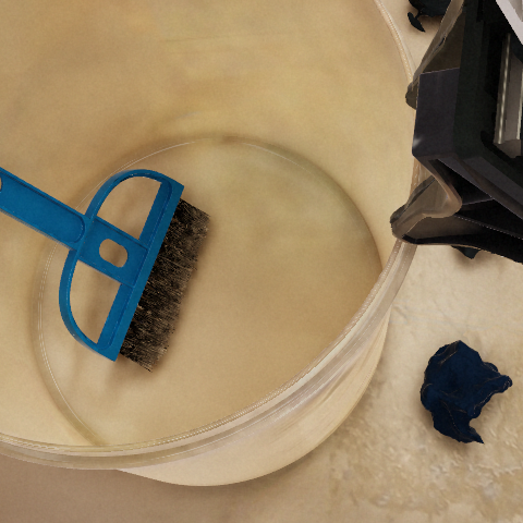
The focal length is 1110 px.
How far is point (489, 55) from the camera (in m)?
0.256
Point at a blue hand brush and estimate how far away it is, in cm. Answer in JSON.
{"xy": [50, 211], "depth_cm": 56.7}
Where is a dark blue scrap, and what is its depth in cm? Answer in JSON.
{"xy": [476, 380], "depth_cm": 59.1}
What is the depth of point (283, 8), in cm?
49.7
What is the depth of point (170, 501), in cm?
61.5
